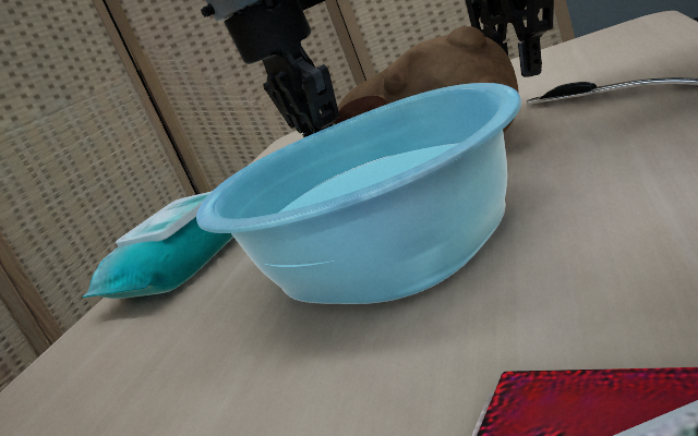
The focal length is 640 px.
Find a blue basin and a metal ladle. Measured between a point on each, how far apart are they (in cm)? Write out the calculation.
Blue basin: pixel (329, 223), depth ≈ 40.3 cm
Metal ladle: pixel (592, 87), depth ≈ 70.6 cm
Offset in the image plane ≈ 31.5 cm
Depth offset = 70.6 - 40.3 = 30.3 cm
Total distance = √(offset in the image plane² + depth offset²) = √(31.5² + 30.3²) = 43.7 cm
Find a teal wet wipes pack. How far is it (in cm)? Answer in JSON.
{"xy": [173, 261], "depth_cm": 62.4}
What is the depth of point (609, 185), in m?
0.49
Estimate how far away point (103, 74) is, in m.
1.24
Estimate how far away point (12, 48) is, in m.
1.07
